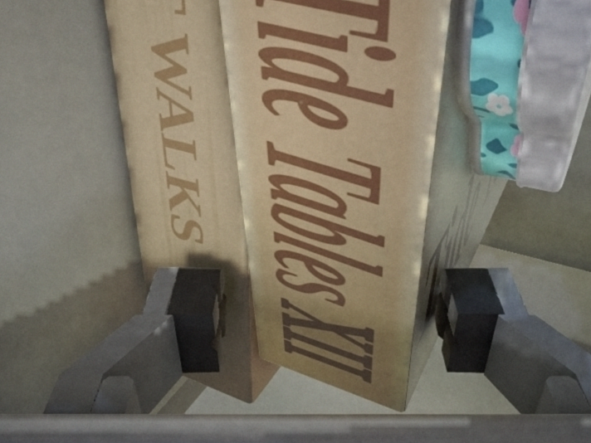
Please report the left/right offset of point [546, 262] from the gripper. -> right: 0.090 m
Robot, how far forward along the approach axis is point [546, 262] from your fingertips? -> 0.082 m
